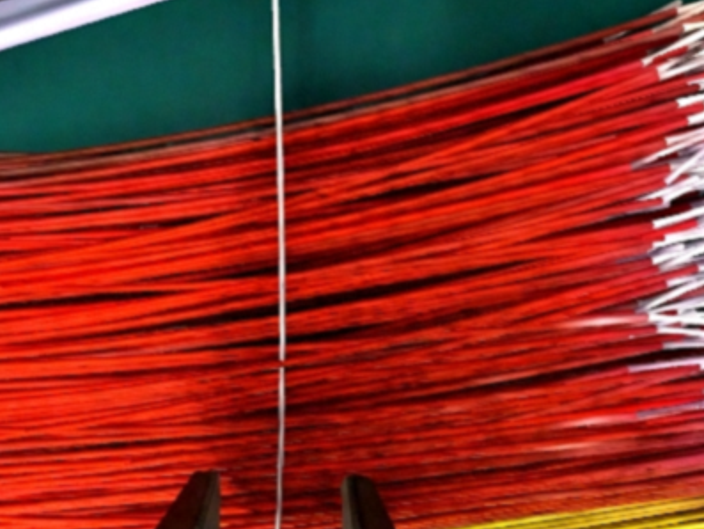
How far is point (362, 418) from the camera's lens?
103mm

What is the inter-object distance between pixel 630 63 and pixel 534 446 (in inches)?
2.97

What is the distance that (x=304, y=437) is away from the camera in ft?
0.34

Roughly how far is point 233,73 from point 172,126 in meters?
0.02

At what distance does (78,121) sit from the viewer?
0.09 metres

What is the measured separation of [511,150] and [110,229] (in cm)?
8.0

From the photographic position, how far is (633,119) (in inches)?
3.73

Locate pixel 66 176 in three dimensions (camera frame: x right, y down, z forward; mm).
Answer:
(-58, -18, 91)

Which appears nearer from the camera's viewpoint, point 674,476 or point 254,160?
point 254,160

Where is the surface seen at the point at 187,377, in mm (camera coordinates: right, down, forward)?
(-33, 22, 97)

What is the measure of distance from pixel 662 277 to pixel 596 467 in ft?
0.14

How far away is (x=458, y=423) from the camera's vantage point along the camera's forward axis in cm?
10.8

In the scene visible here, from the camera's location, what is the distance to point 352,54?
0.315ft

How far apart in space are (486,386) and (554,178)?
1.75 inches

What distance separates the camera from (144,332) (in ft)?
0.32

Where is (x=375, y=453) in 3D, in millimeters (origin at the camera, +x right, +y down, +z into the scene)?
(4, 38, 105)

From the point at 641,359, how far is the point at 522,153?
50mm

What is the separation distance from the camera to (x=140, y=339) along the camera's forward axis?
9.5 cm

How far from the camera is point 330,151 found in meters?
0.09
